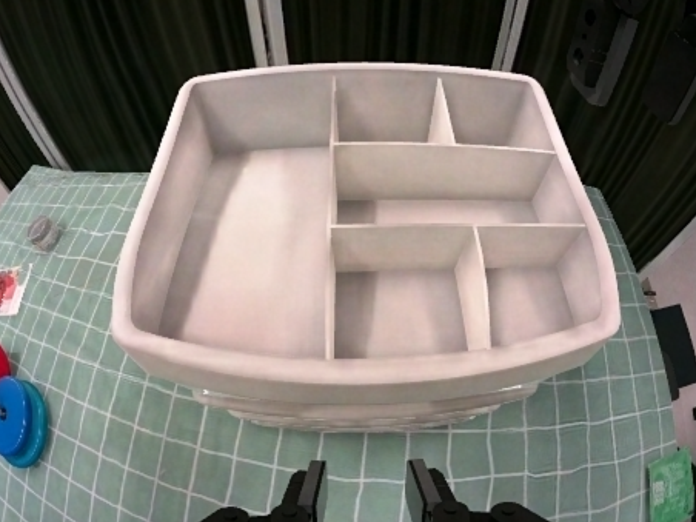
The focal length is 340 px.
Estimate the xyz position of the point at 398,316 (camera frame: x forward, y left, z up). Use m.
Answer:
(0.145, -0.021, -0.024)

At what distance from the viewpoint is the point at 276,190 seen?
0.188 metres

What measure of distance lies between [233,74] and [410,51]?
1.741 ft

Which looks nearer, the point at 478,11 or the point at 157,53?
the point at 478,11

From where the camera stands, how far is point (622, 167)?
57.2 cm

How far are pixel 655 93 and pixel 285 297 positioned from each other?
0.192 m

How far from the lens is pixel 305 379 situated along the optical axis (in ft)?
0.366

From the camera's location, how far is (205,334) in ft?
0.465

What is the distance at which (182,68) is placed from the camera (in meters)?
0.556

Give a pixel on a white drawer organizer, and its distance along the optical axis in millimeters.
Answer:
[336,233], 133 millimeters

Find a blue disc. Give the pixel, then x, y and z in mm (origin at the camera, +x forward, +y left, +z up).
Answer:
(17, 394), at (256, 401, -169)

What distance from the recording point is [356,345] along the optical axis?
139mm

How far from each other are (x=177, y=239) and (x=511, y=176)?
7.08 inches

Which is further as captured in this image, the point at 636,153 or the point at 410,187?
the point at 636,153

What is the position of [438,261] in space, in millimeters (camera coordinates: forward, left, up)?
(151, -41, 0)

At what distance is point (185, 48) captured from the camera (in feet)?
1.722

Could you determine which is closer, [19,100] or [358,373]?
[358,373]

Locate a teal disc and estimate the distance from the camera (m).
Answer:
(40, 416), 0.260 m

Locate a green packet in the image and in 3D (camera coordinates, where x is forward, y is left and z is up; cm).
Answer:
(669, 473), at (21.1, -36.0, -24.9)

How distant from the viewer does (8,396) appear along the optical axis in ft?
0.828

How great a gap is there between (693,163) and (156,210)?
930mm
